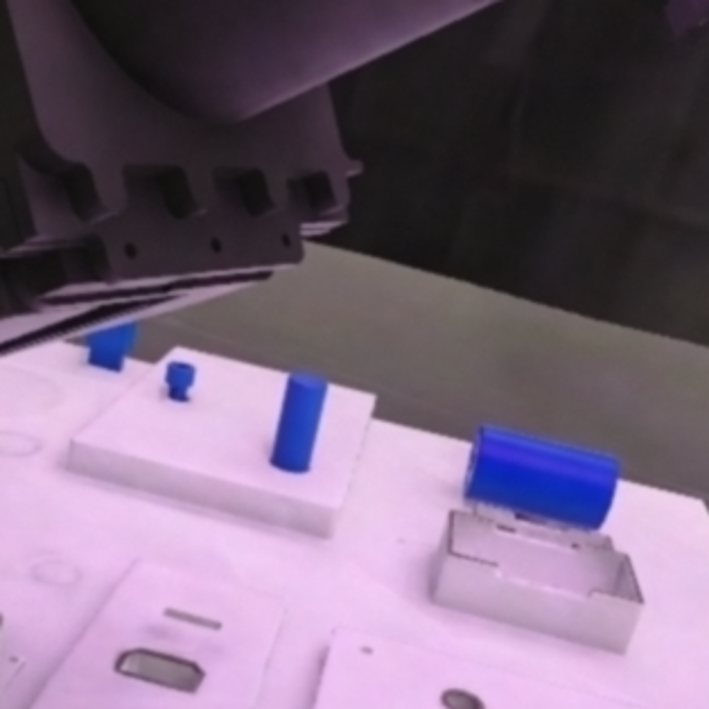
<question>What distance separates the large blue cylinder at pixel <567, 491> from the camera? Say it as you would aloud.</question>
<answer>Forty-two centimetres.</answer>
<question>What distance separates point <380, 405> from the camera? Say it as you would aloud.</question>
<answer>Fifty-six centimetres.</answer>
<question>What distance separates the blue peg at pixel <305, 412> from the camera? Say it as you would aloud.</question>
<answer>Thirty-eight centimetres.</answer>
